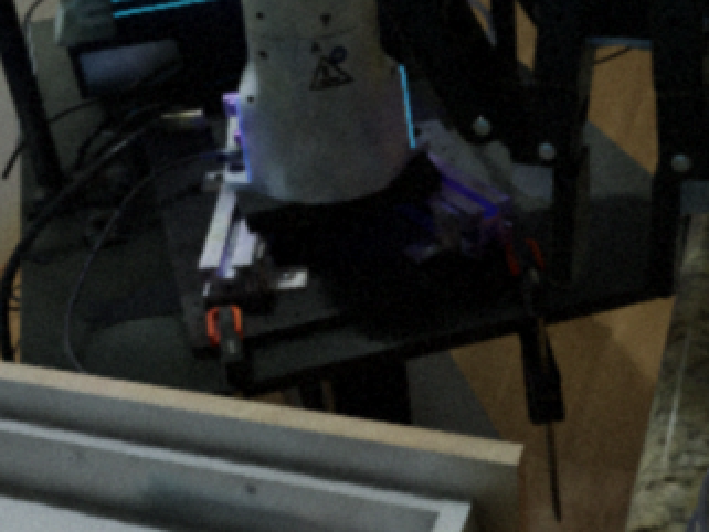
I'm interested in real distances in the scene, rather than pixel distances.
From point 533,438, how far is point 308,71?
1118 mm

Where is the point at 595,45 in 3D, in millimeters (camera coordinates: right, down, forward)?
(62, -57, 283)

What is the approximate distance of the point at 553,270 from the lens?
32.0 centimetres

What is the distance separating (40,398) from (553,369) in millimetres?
399

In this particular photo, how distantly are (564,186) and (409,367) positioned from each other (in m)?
1.432

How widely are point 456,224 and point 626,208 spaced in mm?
181

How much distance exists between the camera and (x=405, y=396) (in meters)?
0.990

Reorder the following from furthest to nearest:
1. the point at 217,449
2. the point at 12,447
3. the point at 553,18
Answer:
the point at 12,447 → the point at 217,449 → the point at 553,18

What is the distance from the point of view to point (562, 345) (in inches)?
80.68

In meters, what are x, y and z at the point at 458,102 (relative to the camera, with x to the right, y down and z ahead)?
(0.028, -0.045, 0.300)

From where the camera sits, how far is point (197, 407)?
0.706m

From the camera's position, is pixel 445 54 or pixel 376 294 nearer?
pixel 445 54

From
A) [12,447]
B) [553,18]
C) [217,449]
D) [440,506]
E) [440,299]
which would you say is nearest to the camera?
[553,18]

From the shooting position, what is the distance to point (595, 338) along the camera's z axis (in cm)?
205.6

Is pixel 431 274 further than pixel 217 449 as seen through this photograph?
Yes

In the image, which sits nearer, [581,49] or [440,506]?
[581,49]

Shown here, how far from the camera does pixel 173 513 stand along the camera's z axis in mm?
738

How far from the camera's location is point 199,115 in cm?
105.4

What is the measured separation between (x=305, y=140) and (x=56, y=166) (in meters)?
0.372

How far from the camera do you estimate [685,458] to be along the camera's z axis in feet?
1.840

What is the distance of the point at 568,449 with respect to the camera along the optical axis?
1815mm

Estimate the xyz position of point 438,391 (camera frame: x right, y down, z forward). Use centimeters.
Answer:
(12.6, 18.9, 166.9)

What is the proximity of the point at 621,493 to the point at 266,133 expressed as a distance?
1.047 m
